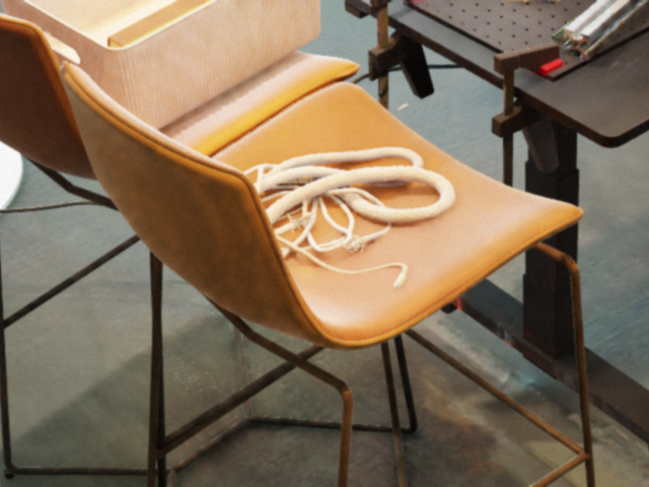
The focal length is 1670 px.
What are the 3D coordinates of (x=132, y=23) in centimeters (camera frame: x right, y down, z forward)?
(-28.8, -32.9, 251.3)

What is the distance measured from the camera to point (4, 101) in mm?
2139

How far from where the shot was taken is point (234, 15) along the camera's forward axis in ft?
7.527

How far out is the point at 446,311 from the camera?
9.777 ft

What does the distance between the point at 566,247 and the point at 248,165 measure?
25.34 inches

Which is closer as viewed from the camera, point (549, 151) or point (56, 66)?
point (56, 66)

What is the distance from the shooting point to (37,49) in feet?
6.577

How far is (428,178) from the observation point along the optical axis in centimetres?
214.4

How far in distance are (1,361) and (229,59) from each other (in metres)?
0.674

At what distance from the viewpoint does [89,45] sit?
2.213 meters

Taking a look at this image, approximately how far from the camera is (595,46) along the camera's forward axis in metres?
2.249

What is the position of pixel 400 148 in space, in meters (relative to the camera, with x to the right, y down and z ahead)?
(0.100, -0.126, 2.218)

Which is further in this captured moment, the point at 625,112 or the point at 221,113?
the point at 221,113

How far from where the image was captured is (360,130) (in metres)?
2.257

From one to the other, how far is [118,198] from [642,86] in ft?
2.335

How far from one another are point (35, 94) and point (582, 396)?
824mm

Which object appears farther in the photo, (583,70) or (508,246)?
(583,70)
